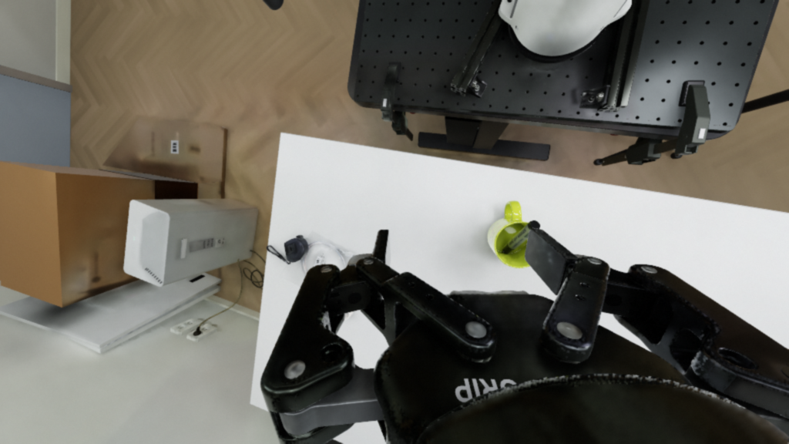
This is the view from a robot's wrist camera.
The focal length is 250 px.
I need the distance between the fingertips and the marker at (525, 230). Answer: 322 mm
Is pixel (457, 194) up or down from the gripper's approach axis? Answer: Down
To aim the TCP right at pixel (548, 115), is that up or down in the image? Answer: Up
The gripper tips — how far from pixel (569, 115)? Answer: 436 mm
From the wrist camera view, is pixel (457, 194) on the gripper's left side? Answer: No
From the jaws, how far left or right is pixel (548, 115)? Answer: 226 mm right
